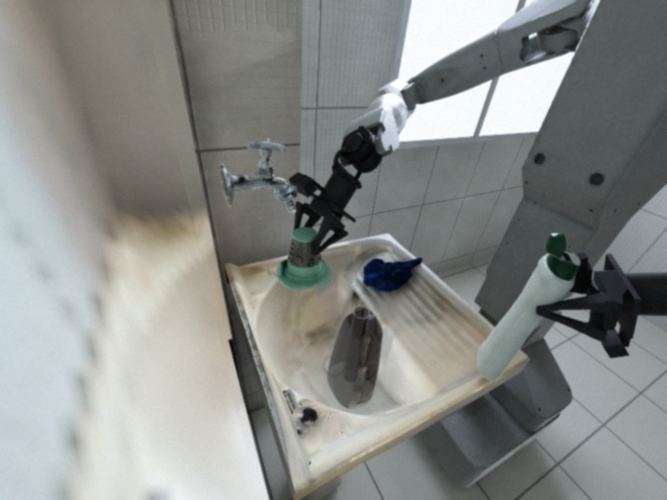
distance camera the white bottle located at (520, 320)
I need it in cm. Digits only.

45.2

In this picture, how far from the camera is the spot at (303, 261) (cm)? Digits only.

57.6

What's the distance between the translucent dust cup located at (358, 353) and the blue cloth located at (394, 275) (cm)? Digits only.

27.5

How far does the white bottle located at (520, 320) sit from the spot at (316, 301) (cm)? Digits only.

54.7

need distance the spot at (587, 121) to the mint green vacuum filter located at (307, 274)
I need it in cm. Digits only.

62.1

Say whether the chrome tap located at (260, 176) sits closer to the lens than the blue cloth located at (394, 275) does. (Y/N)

Y.

